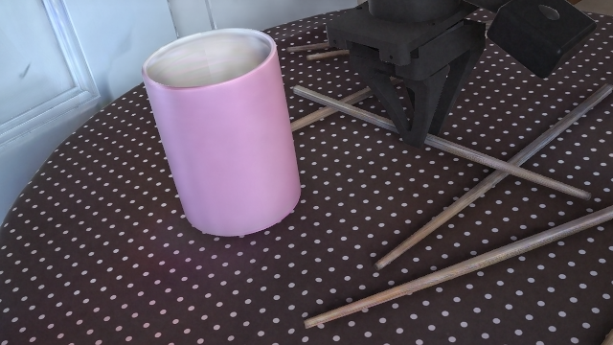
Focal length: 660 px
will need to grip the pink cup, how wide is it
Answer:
7.9 centimetres
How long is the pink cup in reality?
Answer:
13.5 centimetres
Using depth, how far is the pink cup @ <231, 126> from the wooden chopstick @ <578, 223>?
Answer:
20.9 centimetres
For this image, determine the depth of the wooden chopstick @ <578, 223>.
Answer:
38.1 centimetres
